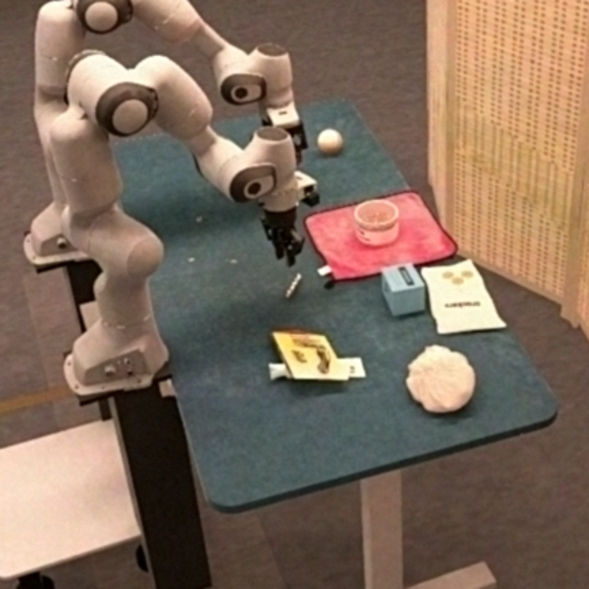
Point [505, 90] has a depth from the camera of 10.9 ft.
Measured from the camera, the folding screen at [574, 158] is 10.7 ft away.
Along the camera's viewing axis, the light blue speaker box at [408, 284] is 8.3 ft out.
